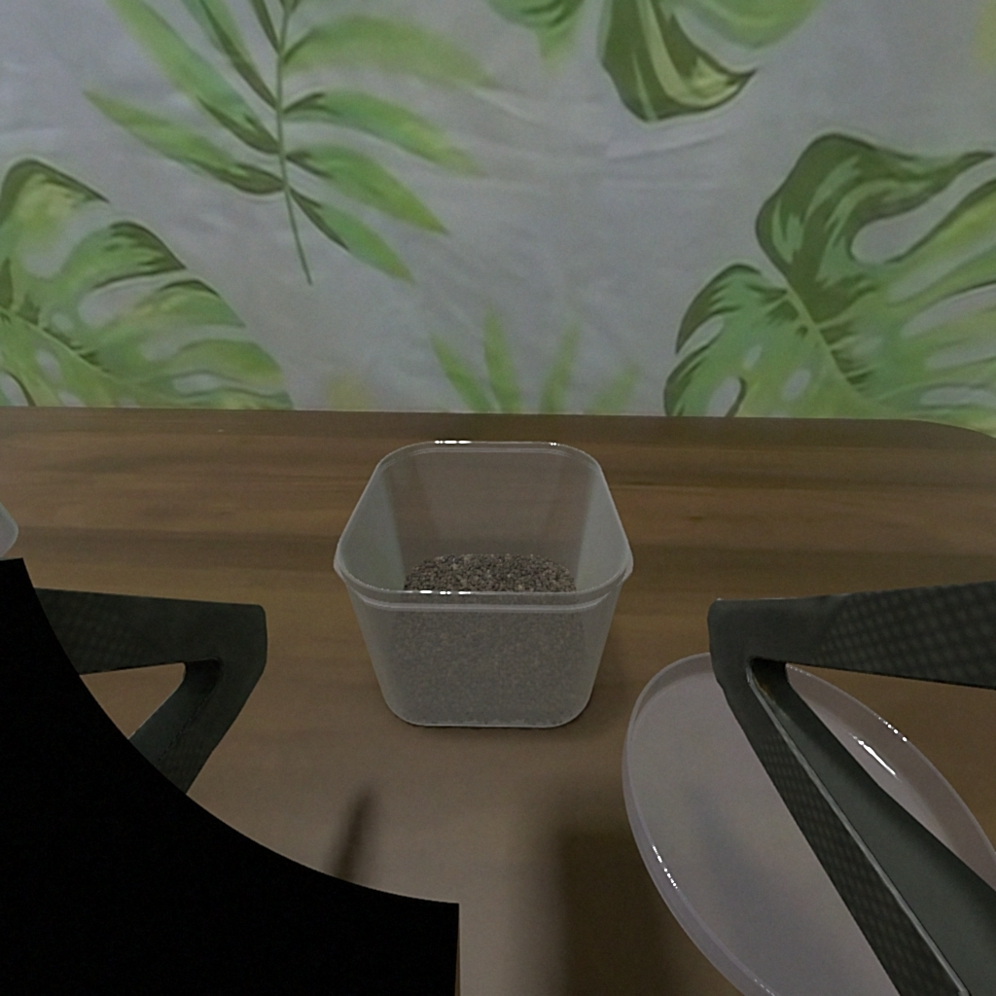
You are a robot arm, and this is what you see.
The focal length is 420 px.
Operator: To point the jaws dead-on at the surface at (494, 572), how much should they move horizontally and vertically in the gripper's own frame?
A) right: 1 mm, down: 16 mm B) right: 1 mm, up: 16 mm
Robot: A
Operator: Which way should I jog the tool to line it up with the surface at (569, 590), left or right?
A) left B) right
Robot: B
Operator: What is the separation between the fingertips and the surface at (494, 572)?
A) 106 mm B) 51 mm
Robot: A
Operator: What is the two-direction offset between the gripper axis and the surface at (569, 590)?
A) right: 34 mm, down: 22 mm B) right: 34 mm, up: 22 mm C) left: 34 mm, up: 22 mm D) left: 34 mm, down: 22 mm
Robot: A
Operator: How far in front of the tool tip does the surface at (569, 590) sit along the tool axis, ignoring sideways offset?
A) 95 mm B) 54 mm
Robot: A
